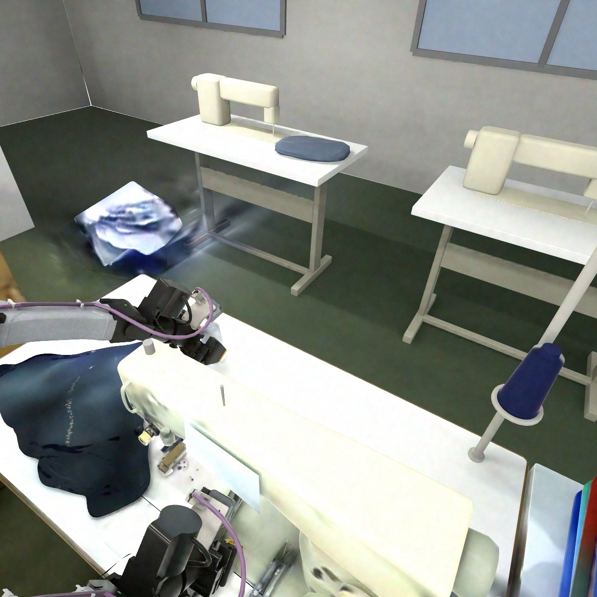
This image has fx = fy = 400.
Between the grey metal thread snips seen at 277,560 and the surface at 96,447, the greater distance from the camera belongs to the surface at 96,447.
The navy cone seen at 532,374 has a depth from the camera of 564mm.
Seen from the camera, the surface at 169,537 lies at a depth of 477mm.
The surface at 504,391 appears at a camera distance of 616mm.
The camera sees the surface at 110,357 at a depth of 974mm.
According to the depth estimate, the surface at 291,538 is 688mm from the camera.
